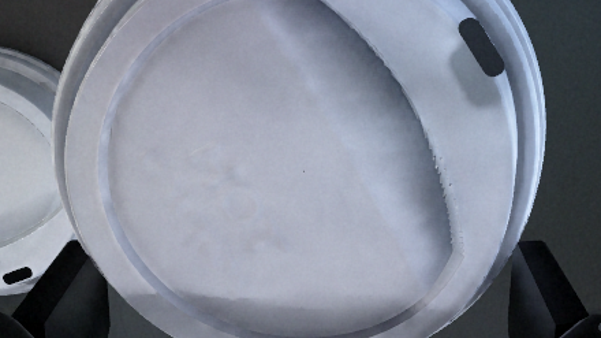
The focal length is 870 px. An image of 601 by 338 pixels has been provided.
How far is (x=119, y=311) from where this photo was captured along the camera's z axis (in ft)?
1.086

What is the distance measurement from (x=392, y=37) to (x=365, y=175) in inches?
0.96

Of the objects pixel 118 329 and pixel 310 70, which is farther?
pixel 118 329

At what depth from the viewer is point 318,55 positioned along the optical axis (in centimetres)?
14.6

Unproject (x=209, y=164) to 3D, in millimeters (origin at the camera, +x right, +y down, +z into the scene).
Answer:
(-16, -1, 150)

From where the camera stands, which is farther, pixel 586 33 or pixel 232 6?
pixel 586 33

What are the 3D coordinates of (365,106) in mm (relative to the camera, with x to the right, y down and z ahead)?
(11, -11, 149)

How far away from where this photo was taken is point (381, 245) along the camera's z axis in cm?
15.3

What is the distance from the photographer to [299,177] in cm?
14.9

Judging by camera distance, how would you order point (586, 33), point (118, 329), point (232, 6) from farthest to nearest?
point (118, 329) > point (586, 33) > point (232, 6)

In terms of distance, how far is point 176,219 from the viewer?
6.04 inches

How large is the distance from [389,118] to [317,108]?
0.045 feet

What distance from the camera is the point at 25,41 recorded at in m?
0.303

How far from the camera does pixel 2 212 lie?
0.302 meters

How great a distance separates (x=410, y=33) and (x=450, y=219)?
36 millimetres

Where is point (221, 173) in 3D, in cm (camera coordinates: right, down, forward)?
(-1.3, 0.1, 15.0)

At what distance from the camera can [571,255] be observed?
0.322 metres

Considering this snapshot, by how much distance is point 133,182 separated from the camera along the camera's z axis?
0.152 metres

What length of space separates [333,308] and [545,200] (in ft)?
0.593

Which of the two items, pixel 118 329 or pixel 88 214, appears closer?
pixel 88 214

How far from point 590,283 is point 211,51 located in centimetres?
22.9

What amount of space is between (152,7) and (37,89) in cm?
17.0

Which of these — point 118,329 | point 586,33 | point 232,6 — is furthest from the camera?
point 118,329
